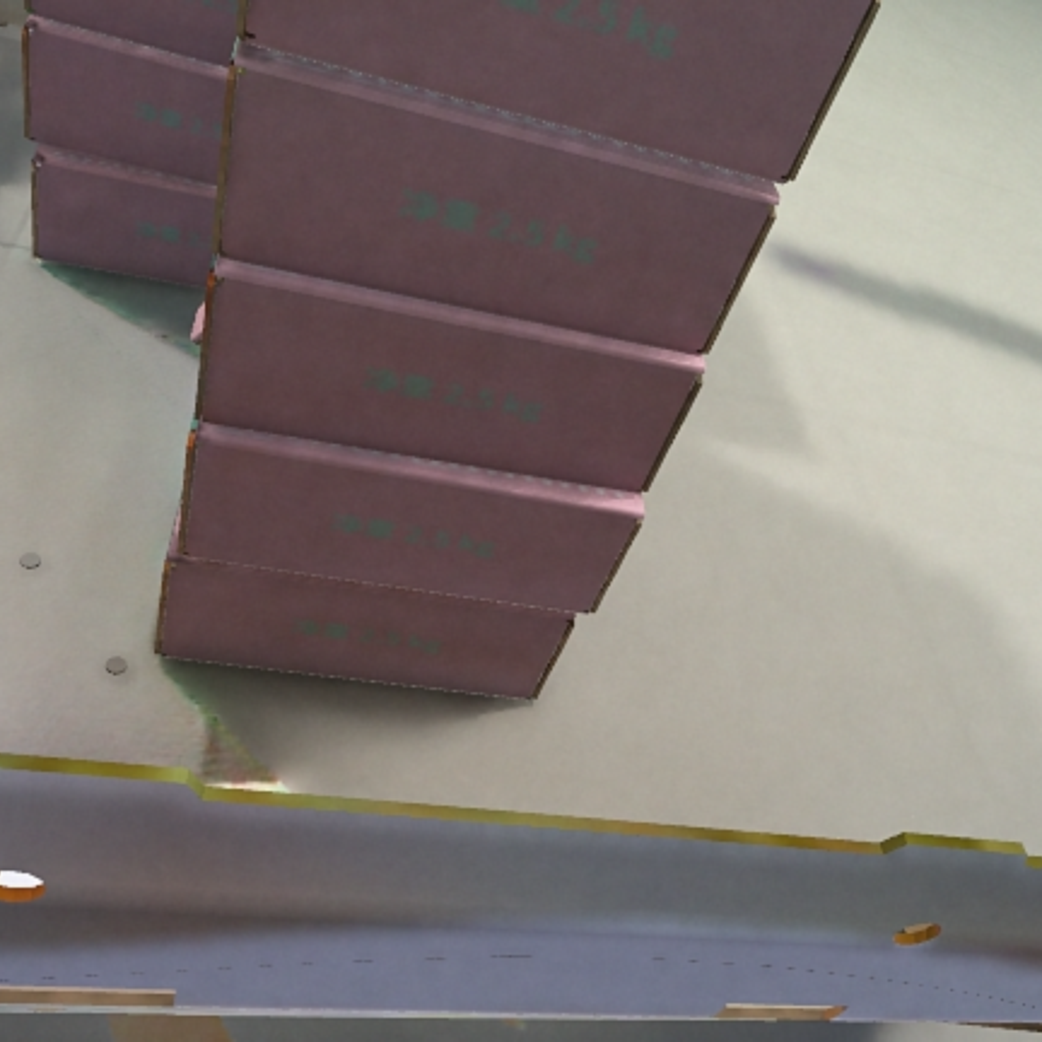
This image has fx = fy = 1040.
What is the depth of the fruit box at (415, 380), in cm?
53.7
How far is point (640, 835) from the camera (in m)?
0.203
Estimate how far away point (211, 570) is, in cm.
60.2
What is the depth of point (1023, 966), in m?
0.275
